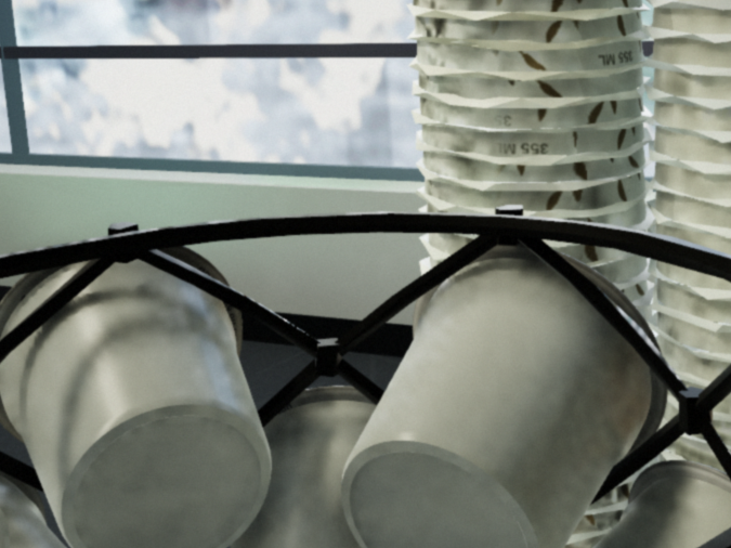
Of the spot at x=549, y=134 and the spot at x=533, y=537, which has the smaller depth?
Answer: spot at x=533, y=537
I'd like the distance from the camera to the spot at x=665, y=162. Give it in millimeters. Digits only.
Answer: 448
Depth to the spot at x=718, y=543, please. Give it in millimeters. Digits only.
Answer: 105
